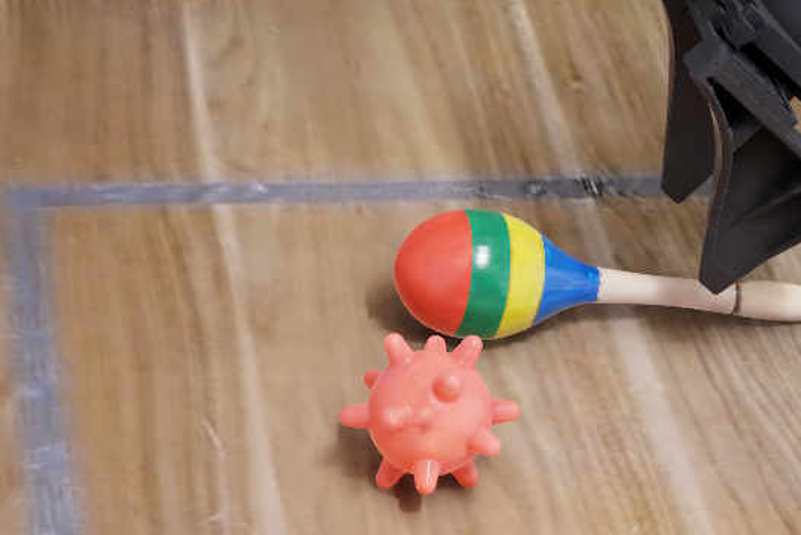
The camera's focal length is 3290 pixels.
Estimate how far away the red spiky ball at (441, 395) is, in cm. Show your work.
Actual size: about 7.3 cm
Edges: (384, 489), (477, 337)
Apparent size = sqrt((477 - 384)^2 + (489 - 337)^2) = 178 px
Distance from the camera = focal length * actual size / apparent size = 3290 * 7.3 / 178 = 134.9 cm
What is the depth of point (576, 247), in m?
1.519
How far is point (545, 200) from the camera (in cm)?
155.3
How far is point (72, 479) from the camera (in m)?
1.332
